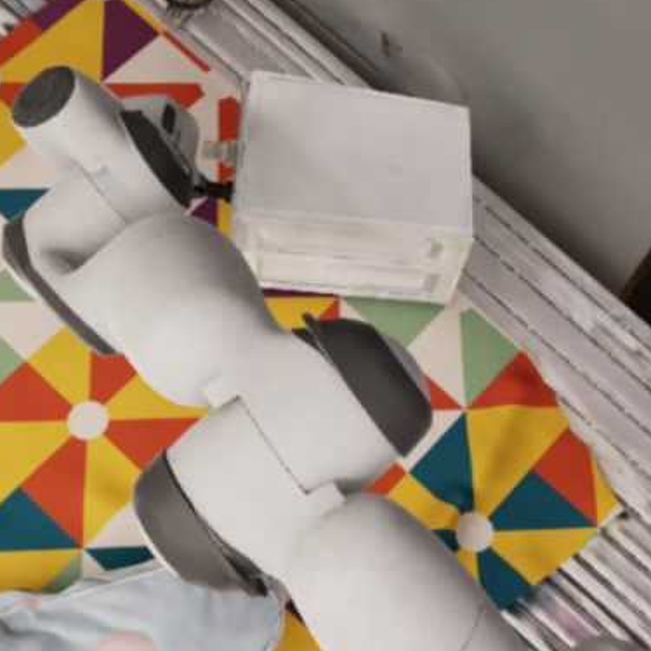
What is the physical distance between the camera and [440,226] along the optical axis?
133.7cm

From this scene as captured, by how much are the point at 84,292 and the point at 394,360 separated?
274 millimetres

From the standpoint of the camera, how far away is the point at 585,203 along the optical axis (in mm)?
1509

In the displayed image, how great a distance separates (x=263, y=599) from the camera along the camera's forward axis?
1.32 metres

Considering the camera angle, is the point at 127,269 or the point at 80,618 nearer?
the point at 127,269

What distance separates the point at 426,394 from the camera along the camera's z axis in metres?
0.93

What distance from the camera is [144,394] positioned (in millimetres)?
1473

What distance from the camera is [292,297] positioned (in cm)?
151.4

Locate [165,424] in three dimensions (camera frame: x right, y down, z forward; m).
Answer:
(-0.168, 0.104, 1.463)

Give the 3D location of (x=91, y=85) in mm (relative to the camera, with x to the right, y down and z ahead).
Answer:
(-210, -216, 1230)

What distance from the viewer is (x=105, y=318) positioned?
3.380ft

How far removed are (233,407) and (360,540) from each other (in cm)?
13.1

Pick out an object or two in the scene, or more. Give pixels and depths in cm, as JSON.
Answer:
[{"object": "white drawer cabinet", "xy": [318, 184], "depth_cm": 134.6}]

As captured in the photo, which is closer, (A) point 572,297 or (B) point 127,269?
(B) point 127,269

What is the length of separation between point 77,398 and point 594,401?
56.2 centimetres

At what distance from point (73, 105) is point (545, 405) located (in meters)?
0.61

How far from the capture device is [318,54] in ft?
5.31
